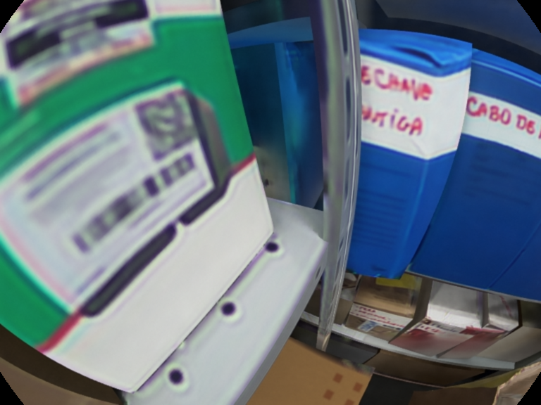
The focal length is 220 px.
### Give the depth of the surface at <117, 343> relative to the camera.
63 mm

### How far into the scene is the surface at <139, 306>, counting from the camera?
73 mm

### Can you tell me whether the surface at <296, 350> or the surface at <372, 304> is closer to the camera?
the surface at <296, 350>

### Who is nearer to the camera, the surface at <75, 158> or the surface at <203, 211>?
the surface at <75, 158>

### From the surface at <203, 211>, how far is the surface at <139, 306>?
51 mm

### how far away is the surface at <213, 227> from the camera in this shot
103 mm

